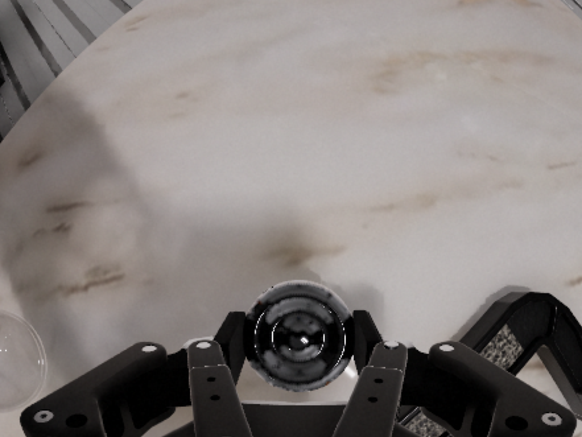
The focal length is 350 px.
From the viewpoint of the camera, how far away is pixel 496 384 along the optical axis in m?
0.075

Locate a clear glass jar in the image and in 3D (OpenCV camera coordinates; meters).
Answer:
(4, 379), at (-0.183, 0.100, 0.150)

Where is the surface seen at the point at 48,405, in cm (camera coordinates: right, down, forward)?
(-6.3, 4.8, 6.5)

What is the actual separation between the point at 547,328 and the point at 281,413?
0.644 feet

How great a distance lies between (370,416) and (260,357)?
0.086 meters

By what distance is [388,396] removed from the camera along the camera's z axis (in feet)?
0.241

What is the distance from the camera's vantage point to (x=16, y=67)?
0.266m

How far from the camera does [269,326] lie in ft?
0.488

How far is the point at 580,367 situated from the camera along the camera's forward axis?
167 mm

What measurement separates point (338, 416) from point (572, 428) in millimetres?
59

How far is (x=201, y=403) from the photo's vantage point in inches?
2.81

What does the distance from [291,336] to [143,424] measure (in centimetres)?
7.4

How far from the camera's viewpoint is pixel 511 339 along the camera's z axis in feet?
0.576

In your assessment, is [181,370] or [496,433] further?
[181,370]

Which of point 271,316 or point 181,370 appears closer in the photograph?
point 181,370

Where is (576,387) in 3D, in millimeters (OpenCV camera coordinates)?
(195, 116, 160)

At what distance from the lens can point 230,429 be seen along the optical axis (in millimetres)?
62
